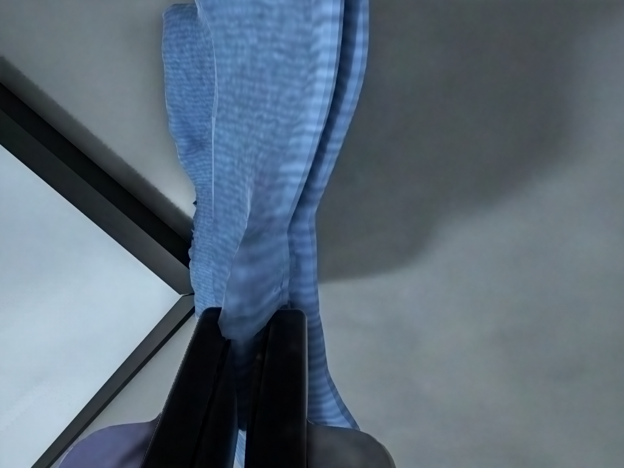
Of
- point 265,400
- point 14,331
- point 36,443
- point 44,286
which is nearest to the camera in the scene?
point 265,400

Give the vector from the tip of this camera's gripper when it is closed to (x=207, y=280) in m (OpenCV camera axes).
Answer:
(-0.041, 0.000, 0.122)

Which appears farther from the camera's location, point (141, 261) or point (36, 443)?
point (36, 443)

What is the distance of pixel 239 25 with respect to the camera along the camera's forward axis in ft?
0.293

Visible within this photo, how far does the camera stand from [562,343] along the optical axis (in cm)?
20.8

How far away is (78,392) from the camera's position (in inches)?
11.29

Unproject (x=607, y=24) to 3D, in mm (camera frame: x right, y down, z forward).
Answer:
(108, -77, 154)

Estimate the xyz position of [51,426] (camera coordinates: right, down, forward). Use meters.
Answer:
(-0.193, 0.143, 0.310)

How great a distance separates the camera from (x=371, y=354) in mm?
237

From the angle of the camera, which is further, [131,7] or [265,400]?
[131,7]

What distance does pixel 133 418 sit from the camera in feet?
1.012

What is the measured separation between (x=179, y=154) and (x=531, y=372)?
8.16 inches

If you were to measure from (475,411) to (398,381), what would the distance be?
0.149 feet

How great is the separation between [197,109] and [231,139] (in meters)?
0.087

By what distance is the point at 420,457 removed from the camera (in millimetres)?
260

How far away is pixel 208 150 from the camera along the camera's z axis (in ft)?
0.611

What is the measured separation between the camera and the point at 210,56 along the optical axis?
0.150 meters

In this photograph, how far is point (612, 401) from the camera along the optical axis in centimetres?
21.5

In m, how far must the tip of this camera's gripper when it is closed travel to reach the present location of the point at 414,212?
0.131

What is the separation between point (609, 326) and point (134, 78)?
256 mm

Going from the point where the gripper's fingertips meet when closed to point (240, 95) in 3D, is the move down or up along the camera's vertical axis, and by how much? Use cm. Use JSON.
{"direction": "up", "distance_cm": 5.5}

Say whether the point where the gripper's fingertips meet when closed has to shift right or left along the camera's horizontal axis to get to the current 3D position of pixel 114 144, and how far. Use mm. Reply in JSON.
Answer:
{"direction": "left", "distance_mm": 92}

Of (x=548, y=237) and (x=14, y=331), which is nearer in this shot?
(x=548, y=237)

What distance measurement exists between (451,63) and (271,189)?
0.409 ft

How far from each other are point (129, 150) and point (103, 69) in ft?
0.131

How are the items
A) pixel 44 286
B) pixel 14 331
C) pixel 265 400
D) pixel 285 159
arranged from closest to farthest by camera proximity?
pixel 265 400 < pixel 285 159 < pixel 44 286 < pixel 14 331

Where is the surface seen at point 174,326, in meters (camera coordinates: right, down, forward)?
(-0.078, 0.053, 0.239)
